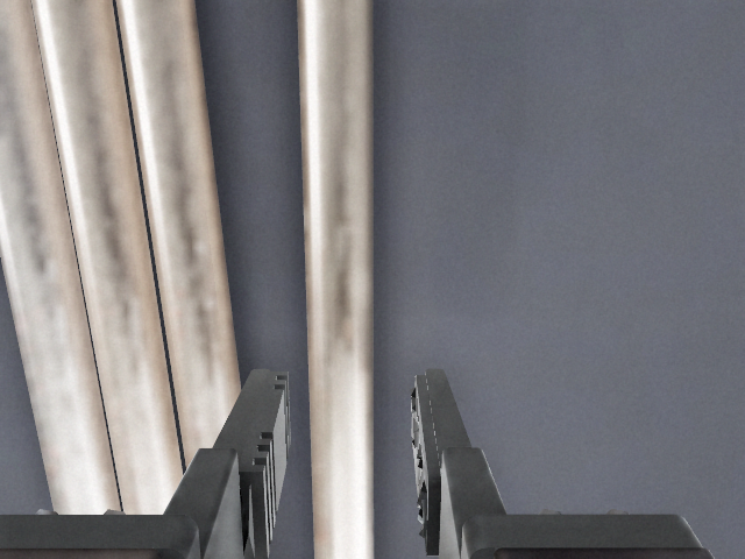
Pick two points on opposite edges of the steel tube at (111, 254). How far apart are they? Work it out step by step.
True span: about 1.4 cm
Edge pixels: (78, 260), (148, 248)
Span in pixels = sqrt((148 - 78)^2 + (260 - 248)^2) = 71 px
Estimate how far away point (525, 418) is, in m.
0.175
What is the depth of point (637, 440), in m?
0.176
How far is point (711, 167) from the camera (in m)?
0.156
